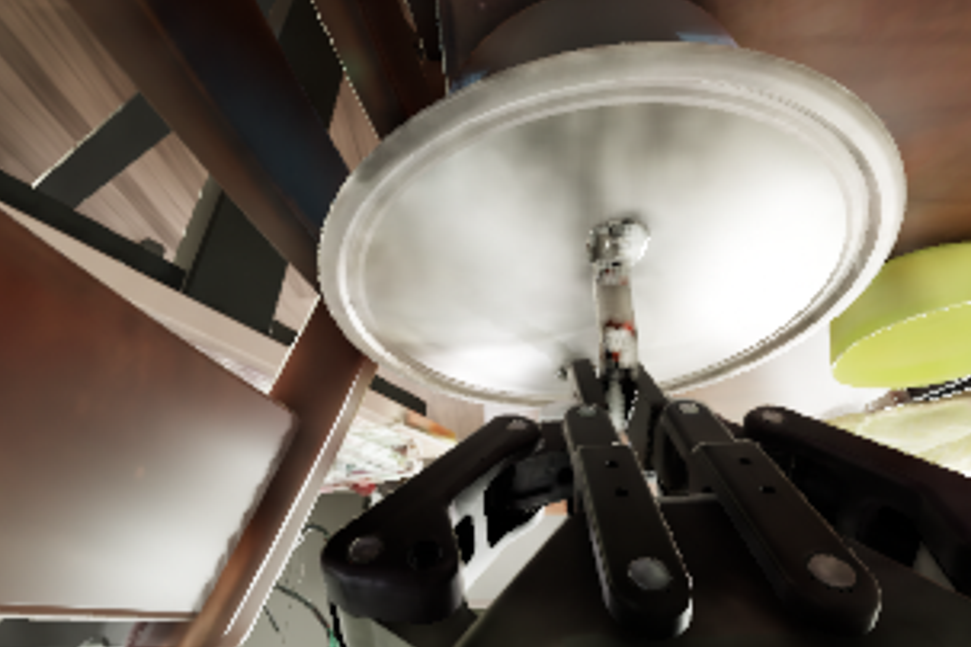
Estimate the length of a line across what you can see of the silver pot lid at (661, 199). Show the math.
True span ≈ 17.7 cm
Edges: (365, 353), (858, 97)
Span in pixels = sqrt((858 - 365)^2 + (353 - 97)^2) = 556 px
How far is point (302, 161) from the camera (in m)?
0.18
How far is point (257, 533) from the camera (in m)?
0.18
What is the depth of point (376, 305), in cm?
18.1
